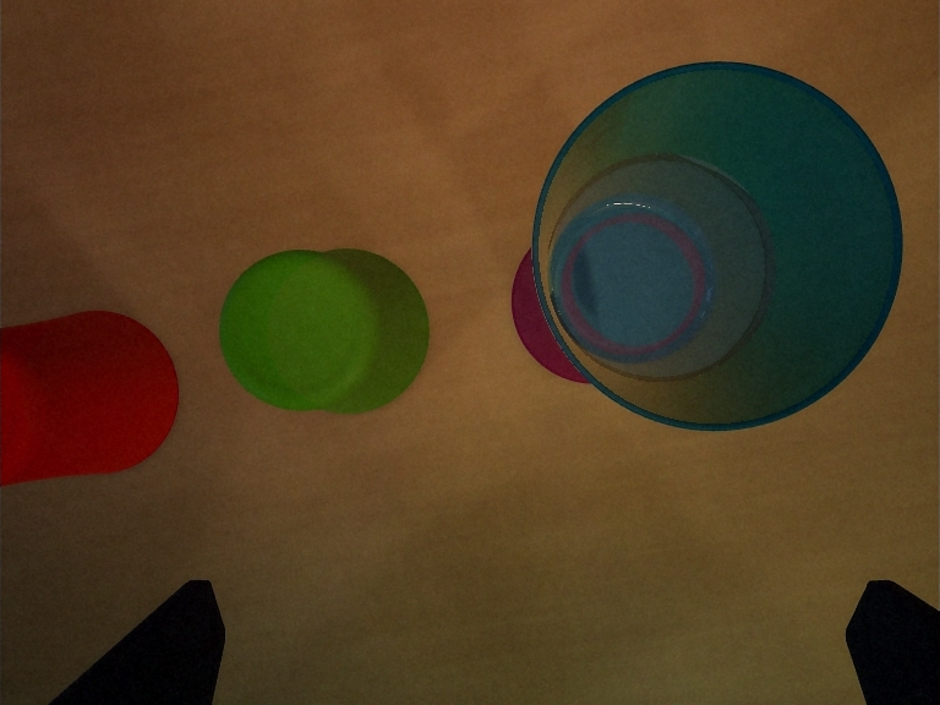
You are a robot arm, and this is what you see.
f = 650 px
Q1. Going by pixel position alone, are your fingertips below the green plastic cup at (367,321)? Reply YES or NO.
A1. YES.

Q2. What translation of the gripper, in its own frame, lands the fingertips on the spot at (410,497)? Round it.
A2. Left: 4 cm, down: 13 cm and forward: 16 cm.

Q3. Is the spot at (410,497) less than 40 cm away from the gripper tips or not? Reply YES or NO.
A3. YES.

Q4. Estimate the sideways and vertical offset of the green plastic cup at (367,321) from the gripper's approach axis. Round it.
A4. Left: 5 cm and down: 2 cm.

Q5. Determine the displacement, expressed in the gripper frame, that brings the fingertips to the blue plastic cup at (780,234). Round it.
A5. Right: 7 cm, up: 2 cm and forward: 10 cm.

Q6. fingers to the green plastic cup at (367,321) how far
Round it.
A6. 14 cm.

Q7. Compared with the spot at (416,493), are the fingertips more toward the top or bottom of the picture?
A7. Bottom.

